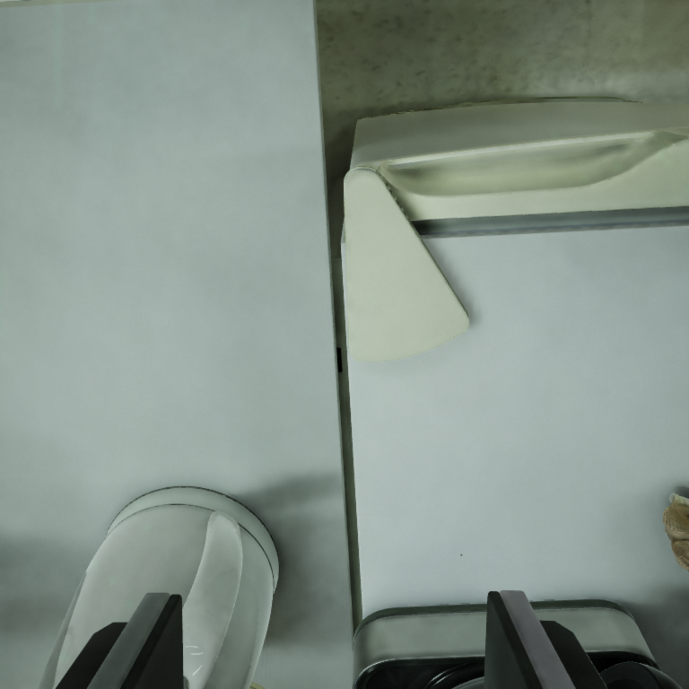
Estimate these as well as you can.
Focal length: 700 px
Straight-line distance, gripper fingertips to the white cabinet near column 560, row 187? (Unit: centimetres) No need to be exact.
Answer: 33
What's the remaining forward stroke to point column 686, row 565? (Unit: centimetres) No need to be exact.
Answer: 28
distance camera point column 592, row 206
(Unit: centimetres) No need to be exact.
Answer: 40
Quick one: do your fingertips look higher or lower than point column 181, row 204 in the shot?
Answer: Lower.
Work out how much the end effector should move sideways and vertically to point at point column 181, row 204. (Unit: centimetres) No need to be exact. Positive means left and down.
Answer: (12, -12)
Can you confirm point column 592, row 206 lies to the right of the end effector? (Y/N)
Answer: Y.
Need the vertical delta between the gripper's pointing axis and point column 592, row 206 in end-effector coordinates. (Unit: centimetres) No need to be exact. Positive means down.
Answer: -10
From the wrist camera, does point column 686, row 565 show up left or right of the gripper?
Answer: right
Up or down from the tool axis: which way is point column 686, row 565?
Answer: down
